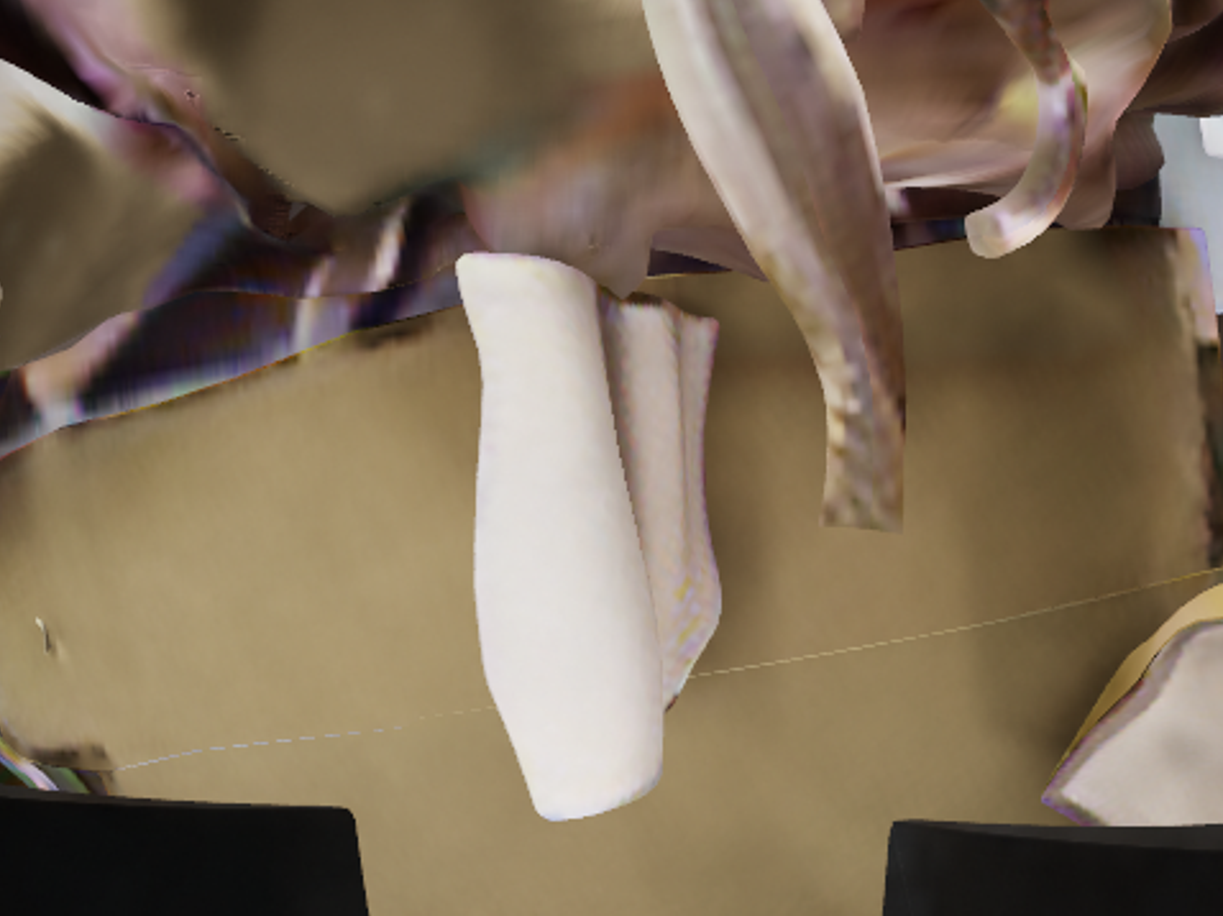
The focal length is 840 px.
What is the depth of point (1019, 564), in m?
0.22
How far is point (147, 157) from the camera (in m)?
0.17
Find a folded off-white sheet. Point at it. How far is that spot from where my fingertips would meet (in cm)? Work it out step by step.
Where the fingertips would meet: at (616, 889), depth ~ 7.4 cm
Folded off-white sheet: at (610, 625), depth ~ 13.6 cm
Ahead = object depth - fingertip depth = 13.6 - 7.4 = 6.2 cm
Right of the fingertips ~ -0.7 cm
Down from the fingertips ~ -1.8 cm
Total distance = sqrt(ahead**2 + right**2 + down**2) = sqrt(6.2**2 + (-0.7)**2 + (-1.8)**2) = 6.5 cm
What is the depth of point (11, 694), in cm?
21.5
